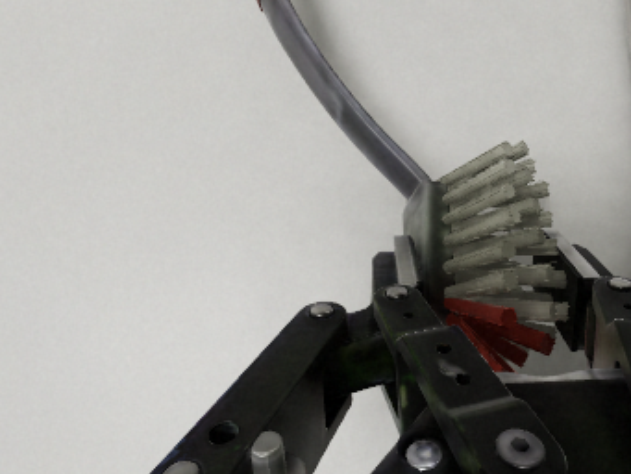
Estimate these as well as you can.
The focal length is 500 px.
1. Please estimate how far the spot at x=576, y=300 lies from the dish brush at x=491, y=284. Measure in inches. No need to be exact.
They're about 1 inch apart.
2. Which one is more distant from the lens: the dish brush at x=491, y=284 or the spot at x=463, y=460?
The dish brush at x=491, y=284 is further.
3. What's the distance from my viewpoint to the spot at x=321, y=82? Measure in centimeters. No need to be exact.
Looks like 17 centimeters.
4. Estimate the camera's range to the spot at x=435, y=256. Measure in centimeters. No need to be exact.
Its depth is about 14 centimeters.
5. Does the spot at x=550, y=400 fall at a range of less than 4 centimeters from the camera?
no
